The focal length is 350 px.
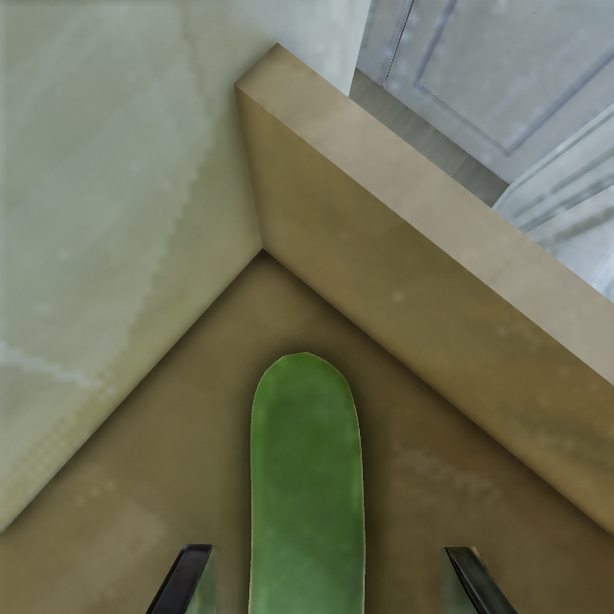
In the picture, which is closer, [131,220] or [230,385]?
[131,220]

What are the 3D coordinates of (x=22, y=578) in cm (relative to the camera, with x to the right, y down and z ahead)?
(-9.0, 8.6, 11.3)

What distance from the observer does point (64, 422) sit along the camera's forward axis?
9.6 centimetres

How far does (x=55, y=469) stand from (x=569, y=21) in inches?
32.74

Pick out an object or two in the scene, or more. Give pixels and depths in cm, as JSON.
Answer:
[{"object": "green-handled utensil", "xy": [316, 528], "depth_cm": 10.2}]

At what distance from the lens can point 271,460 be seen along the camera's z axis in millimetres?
104

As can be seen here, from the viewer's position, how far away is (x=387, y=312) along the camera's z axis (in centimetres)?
9.7

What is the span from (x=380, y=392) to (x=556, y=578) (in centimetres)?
8.7

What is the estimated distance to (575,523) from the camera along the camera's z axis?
0.13 meters

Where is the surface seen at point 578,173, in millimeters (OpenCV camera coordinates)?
(376, -185, 491)

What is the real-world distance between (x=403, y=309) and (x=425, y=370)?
1.62 inches

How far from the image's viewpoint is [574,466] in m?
0.10

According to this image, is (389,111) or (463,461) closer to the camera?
(463,461)

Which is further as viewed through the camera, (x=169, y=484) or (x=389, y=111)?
(x=389, y=111)

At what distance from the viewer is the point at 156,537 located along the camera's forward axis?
0.12 m

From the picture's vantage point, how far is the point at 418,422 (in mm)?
129

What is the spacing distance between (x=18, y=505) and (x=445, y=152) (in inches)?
44.79

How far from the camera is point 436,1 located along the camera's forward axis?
2.169ft
